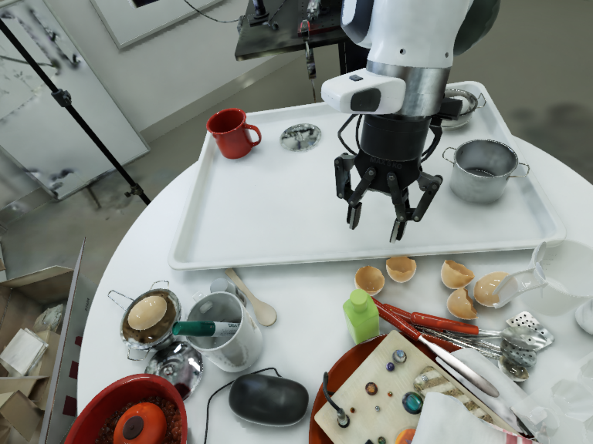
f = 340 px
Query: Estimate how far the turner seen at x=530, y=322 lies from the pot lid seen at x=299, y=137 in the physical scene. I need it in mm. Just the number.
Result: 564
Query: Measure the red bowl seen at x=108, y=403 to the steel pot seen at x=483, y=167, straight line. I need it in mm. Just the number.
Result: 722
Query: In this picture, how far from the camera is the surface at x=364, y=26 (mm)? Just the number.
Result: 367
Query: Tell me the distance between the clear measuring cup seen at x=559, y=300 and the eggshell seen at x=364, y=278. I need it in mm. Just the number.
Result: 248
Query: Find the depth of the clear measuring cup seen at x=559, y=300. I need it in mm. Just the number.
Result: 416
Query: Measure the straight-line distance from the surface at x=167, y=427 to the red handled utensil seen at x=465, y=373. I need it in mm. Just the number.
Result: 394
